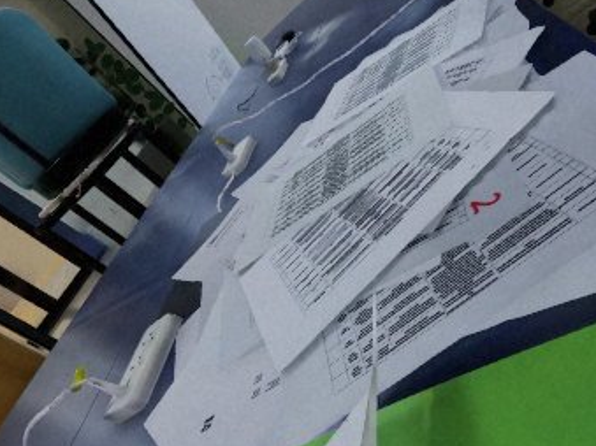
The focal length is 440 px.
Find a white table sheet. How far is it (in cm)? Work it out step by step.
Pixel: (459, 23)
Endpoints: (311, 126), (486, 5)
Span in pixels = √((486 − 311)² + (126 − 5)²) = 213 px
True span ≈ 32.6 cm
Depth = focal length × true span / span in pixels = 440 × 32.6 / 213 = 67.3 cm
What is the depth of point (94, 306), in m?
1.048
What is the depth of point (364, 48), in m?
0.941
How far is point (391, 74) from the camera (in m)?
0.682
